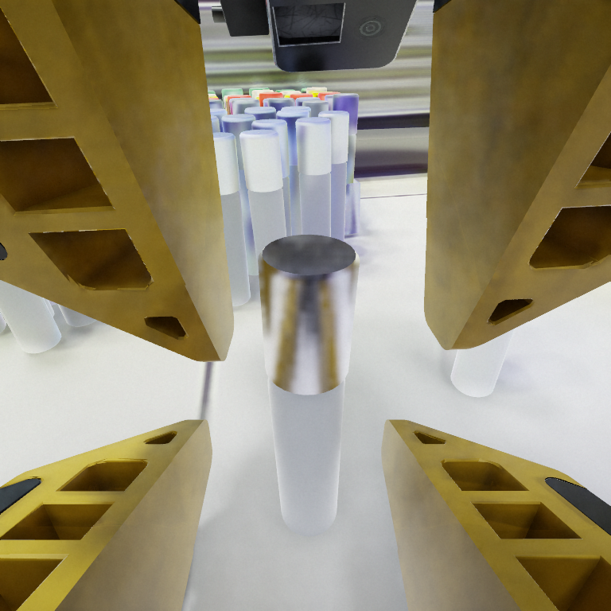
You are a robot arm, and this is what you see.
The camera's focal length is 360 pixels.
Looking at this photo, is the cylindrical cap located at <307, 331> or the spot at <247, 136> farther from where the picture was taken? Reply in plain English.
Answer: Depth comparison of the cylindrical cap located at <307, 331> and the spot at <247, 136>: the farther is the spot at <247, 136>.
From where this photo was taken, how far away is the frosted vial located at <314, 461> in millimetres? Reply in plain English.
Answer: From the look of it, the frosted vial located at <314, 461> is 75 mm from the camera.
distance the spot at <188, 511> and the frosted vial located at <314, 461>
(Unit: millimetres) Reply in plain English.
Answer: Between the spot at <188, 511> and the frosted vial located at <314, 461>, the distance is 30 mm.
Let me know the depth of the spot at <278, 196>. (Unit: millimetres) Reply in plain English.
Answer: Measured from the camera, the spot at <278, 196> is 158 mm away.
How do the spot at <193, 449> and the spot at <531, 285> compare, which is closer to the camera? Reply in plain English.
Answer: Comparing the spot at <193, 449> and the spot at <531, 285>, the smaller distance from the camera belongs to the spot at <531, 285>.
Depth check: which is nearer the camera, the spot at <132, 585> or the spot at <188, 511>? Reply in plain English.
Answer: Out of the spot at <132, 585> and the spot at <188, 511>, closest to the camera is the spot at <132, 585>.
